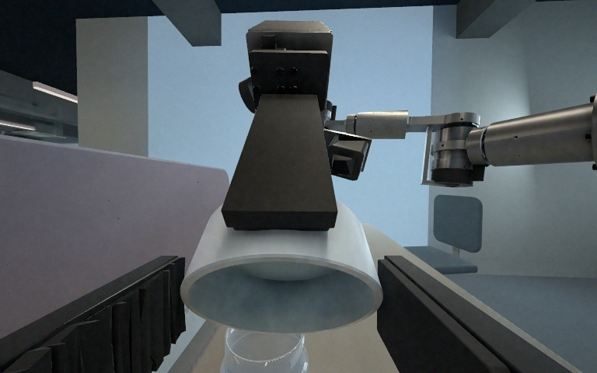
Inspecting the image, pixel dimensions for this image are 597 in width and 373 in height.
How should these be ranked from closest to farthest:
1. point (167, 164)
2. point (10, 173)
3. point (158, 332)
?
1. point (158, 332)
2. point (10, 173)
3. point (167, 164)

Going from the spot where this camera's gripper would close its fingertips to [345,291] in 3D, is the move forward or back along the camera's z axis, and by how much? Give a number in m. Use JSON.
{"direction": "forward", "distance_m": 0.017}

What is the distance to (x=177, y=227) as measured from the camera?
269mm

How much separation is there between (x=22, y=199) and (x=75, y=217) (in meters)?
0.032

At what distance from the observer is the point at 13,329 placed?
11.9cm

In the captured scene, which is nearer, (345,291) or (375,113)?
(345,291)

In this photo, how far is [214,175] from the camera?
1.244ft

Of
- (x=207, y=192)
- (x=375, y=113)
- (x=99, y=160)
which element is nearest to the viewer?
(x=99, y=160)

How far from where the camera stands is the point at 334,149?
0.448 feet

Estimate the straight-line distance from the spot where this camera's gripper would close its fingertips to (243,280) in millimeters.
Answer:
35

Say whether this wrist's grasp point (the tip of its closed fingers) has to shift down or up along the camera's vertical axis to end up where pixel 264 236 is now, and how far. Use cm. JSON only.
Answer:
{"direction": "up", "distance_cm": 2.7}

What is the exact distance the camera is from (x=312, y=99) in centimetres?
10.2

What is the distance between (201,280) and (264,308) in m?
0.037

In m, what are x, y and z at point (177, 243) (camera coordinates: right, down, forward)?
(-0.157, 0.074, 0.268)

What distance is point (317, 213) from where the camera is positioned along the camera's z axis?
5.1 cm

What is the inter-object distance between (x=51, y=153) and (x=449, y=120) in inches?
22.53

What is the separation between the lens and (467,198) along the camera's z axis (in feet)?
5.030

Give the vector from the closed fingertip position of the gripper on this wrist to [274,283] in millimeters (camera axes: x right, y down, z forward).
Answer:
(-6, 12, 34)

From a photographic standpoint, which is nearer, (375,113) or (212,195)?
(212,195)

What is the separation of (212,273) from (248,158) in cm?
5.6

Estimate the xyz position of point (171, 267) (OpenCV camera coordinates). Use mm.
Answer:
(-42, 27, 69)

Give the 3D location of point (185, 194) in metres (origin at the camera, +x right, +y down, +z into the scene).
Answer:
(-0.157, 0.011, 0.287)

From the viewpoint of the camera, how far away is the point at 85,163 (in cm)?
15.9

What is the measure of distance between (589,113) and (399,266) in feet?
1.383

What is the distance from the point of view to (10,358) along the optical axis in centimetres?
3.3

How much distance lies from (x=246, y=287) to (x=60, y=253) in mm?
143

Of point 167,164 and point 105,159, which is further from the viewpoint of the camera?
point 167,164
